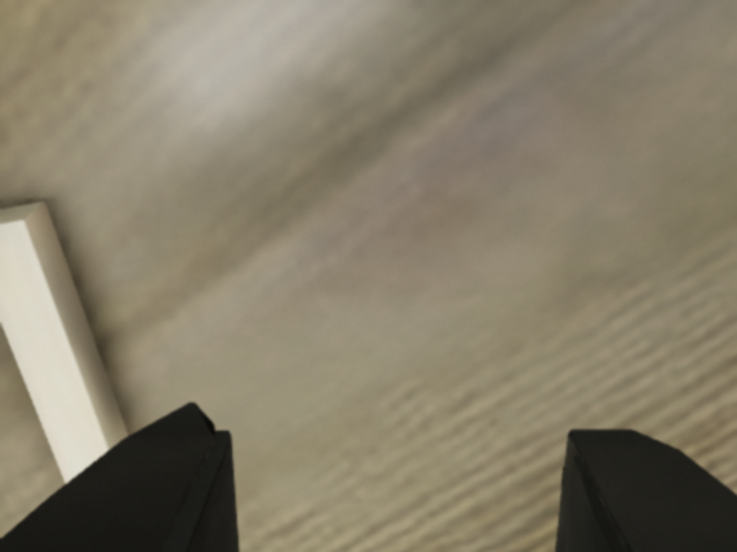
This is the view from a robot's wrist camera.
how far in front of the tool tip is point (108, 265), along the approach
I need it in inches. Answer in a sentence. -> In the pointing direction, the distance still to close between the jaws and point (108, 265) is 2.6 in.
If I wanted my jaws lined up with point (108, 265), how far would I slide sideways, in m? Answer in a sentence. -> Centering the tool tip on point (108, 265) calls for a sideways translation of 0.051 m to the left.
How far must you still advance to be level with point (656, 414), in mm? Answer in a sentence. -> For the fingertips to be even with point (656, 414), the arm must advance 69 mm.
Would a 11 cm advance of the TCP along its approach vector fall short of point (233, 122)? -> no
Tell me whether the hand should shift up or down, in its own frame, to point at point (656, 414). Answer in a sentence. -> To aim directly at point (656, 414), the end effector must shift, in its own frame, down.
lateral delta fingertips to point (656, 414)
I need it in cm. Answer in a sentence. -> The TCP must translate sideways to align with point (656, 414), by 5.0 cm to the right.
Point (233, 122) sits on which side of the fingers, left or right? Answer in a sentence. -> In the photo, point (233, 122) is found to the left of the gripper.
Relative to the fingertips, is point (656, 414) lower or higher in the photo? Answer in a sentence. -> In the photo, point (656, 414) appears higher than the fingertips.
